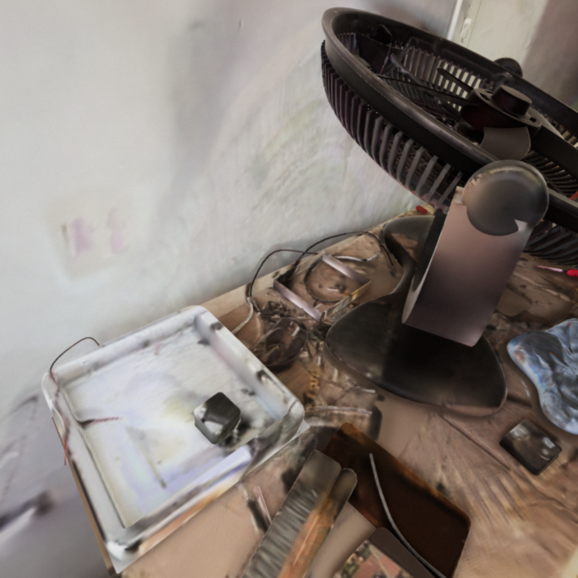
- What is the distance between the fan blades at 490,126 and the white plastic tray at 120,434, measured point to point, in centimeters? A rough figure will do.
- 51 cm
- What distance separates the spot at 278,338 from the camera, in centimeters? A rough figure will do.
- 57 cm
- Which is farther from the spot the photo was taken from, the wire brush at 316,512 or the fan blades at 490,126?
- the fan blades
